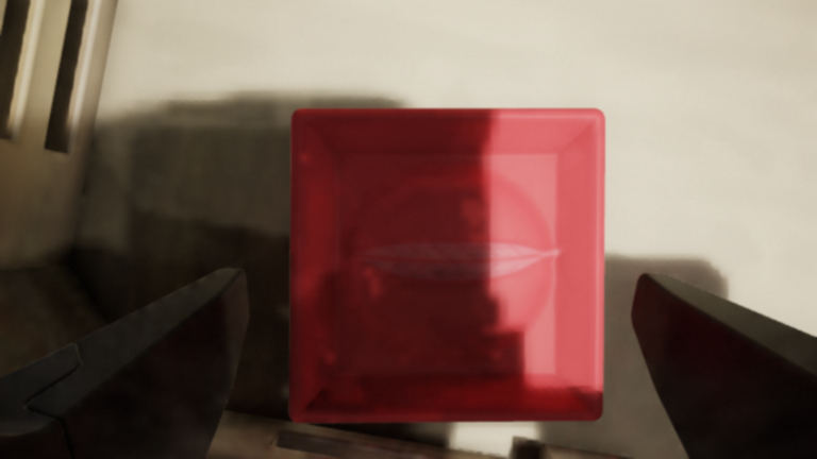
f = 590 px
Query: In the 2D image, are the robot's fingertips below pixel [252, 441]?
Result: no
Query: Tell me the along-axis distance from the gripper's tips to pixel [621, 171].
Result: 51 millimetres
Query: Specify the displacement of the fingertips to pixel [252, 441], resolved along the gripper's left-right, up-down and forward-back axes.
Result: 42 millimetres left, then 43 millimetres down, then 9 millimetres forward
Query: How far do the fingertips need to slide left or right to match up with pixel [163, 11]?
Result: 69 millimetres left
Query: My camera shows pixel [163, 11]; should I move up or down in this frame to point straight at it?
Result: up
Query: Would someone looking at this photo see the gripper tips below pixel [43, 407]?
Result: no
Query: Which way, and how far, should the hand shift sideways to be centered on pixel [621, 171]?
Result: 50 millimetres right
